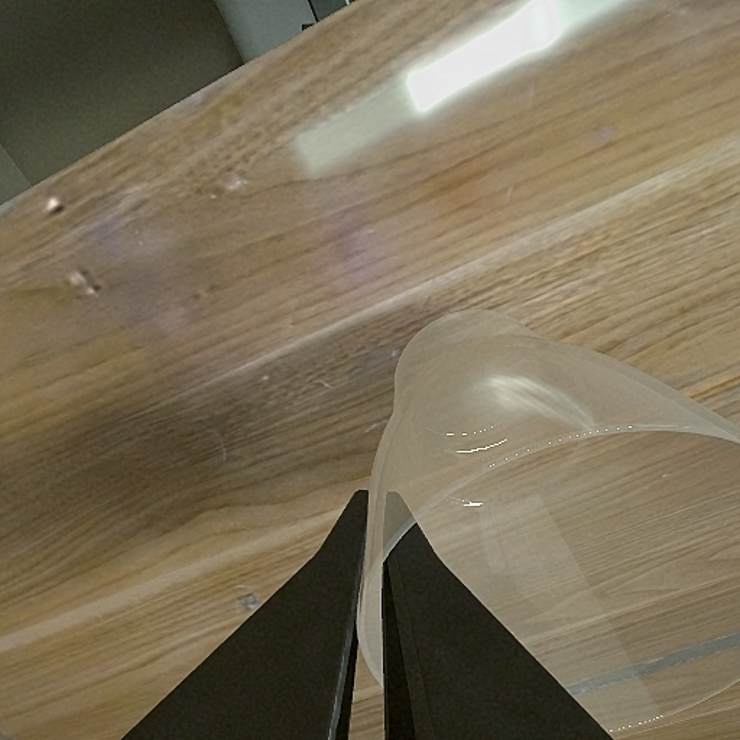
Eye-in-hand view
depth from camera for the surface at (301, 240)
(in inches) 8 inches from the camera.
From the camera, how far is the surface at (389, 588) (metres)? Depth: 0.10 metres.
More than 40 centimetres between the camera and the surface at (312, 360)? No.
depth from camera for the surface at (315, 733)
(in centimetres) Maybe 4 centimetres.
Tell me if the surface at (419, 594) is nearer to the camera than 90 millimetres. Yes.
